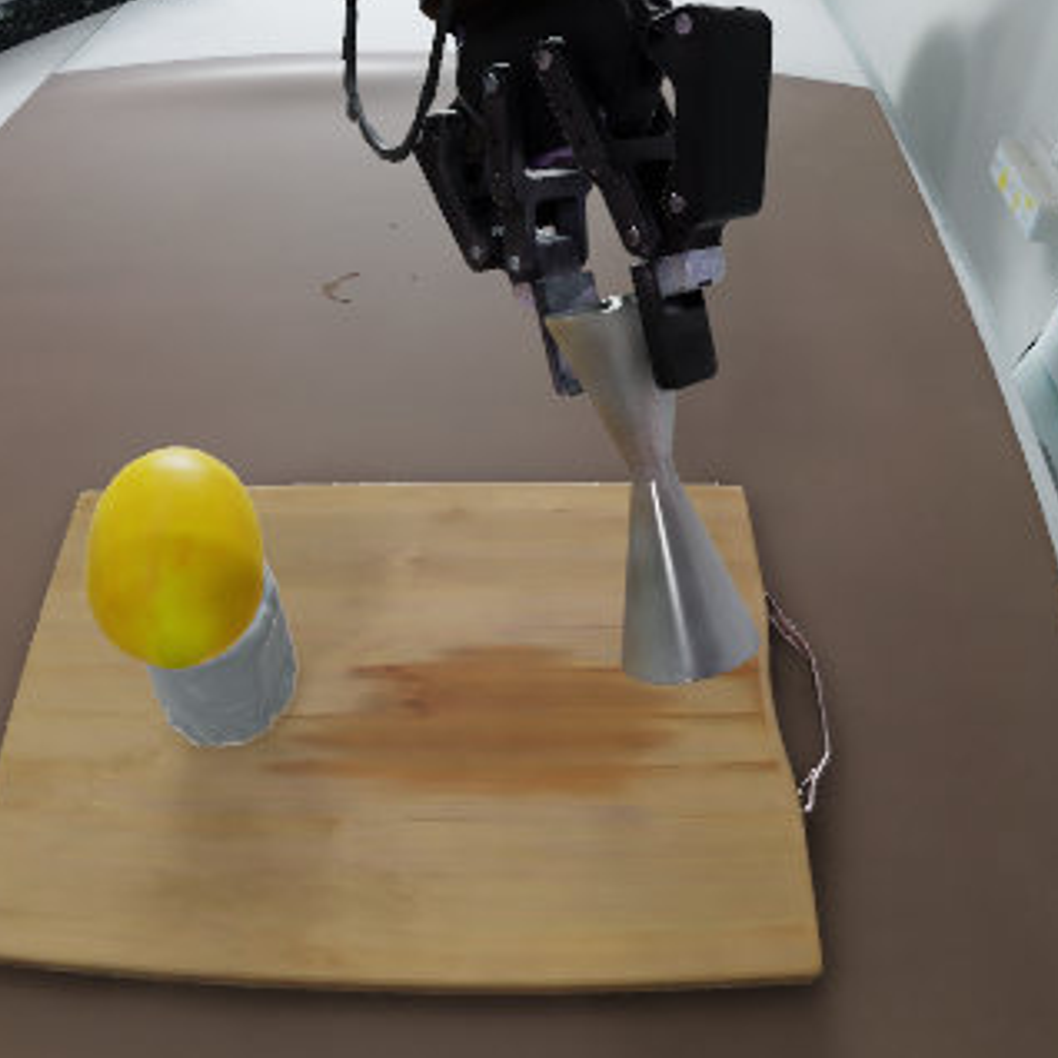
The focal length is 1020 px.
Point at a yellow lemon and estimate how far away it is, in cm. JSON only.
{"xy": [187, 583], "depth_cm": 31.6}
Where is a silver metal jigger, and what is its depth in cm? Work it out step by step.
Pixel: (687, 617)
Edges: (571, 313), (700, 678)
Apparent size = sqrt((700 - 571)^2 + (678 - 313)^2) = 387 px
Real size: about 11.7 cm
Depth = focal length * real size / apparent size = 1020 * 11.7 / 387 = 30.8 cm
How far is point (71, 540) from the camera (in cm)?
46.6
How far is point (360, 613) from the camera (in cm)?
43.9
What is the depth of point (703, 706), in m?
0.410
